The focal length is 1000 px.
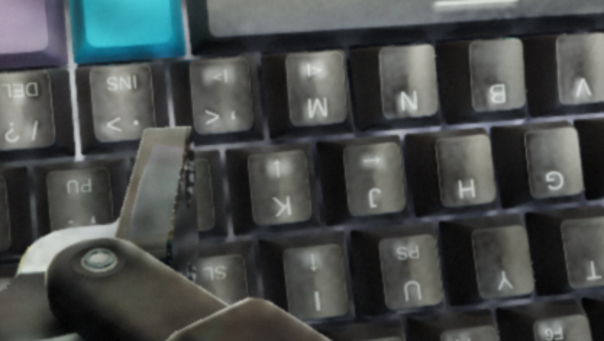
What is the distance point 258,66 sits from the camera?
215 millimetres

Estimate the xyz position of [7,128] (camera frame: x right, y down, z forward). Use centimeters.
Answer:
(-5.6, -0.8, 18.9)

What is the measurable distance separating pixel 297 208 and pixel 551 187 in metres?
0.05

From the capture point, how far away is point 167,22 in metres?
0.20

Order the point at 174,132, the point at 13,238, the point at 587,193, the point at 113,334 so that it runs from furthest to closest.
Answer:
the point at 587,193, the point at 13,238, the point at 174,132, the point at 113,334

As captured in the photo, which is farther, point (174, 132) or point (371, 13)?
point (371, 13)

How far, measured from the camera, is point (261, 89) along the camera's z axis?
0.21 meters

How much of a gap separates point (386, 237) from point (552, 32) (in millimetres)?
68

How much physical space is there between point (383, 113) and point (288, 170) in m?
0.02

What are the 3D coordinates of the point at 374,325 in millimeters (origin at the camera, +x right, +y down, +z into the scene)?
(14, 31, 199)

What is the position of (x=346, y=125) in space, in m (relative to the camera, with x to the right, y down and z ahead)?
(0.009, -0.009, 0.203)

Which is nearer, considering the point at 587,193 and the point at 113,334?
the point at 113,334

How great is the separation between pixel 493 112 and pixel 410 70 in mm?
20

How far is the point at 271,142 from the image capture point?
21.2cm

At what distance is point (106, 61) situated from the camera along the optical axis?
20.4 centimetres

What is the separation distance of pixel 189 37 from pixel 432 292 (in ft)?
0.24

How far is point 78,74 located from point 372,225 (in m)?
0.07

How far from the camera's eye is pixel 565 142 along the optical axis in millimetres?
206

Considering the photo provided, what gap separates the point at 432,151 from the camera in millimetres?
202

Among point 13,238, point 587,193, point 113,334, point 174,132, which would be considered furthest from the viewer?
point 587,193

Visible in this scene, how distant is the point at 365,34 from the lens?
207 millimetres

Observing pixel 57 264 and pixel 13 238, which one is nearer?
pixel 57 264

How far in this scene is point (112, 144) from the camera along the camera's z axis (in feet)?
0.64
